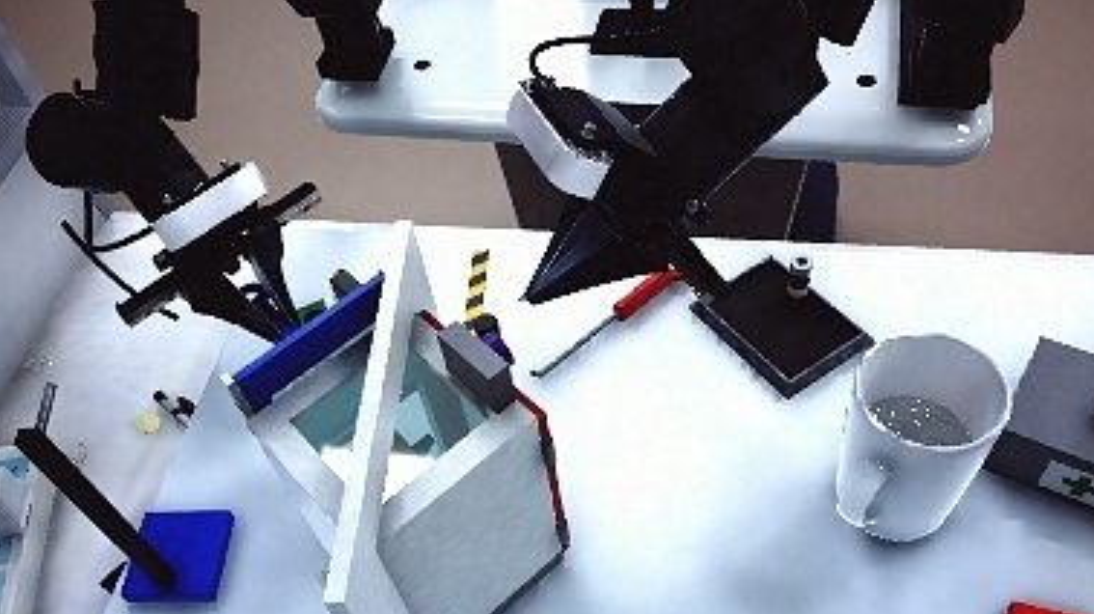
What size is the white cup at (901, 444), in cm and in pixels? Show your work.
Actual span: about 12.6 cm
Edges: (854, 524), (963, 342)
Apparent span = sqrt((963 - 854)^2 + (524 - 342)^2) = 212 px
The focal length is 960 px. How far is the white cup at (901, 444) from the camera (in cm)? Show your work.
Distance from the camera = focal length * actual span / apparent span = 960 * 12.6 / 212 = 57.1 cm
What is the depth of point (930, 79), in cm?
88.9
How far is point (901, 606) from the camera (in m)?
0.60
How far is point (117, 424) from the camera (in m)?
0.85
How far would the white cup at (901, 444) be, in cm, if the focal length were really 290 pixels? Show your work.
Distance from the camera = focal length * actual span / apparent span = 290 * 12.6 / 212 = 17.2 cm
